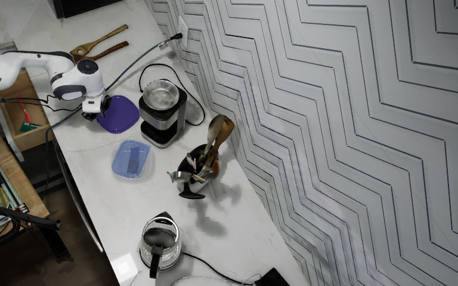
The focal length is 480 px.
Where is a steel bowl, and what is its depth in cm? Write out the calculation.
Pixel: (164, 97)
Endpoints: (142, 95), (179, 95)
Span in the image = 179 - 142 = 37 px
Actual span ~ 13.8 cm
Distance from the camera = focal length * actual span / span in the image = 480 * 13.8 / 37 = 179.0 cm
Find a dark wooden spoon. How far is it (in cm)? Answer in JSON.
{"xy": [123, 44], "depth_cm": 221.0}
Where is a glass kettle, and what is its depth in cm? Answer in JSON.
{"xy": [167, 252], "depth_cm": 160.2}
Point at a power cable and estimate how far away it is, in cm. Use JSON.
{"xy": [162, 47], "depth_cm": 200.0}
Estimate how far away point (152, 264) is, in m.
1.585
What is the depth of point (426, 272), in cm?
112.1
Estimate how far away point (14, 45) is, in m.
2.231
